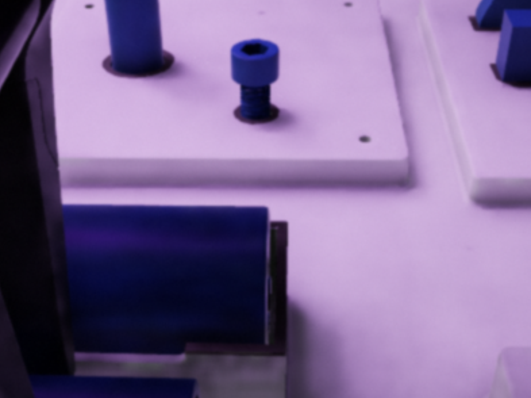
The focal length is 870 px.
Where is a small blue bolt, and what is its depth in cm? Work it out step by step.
Location: (245, 54)
Endpoints: (255, 39), (255, 120)
Span in the image = 120 − 39 = 81 px
Actual span ≈ 2.1 cm
Distance from the camera = focal length × actual span / span in the image = 870 × 2.1 / 81 = 22.6 cm
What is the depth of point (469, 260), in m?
0.198
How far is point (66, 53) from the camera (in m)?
0.273
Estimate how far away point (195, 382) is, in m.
0.127
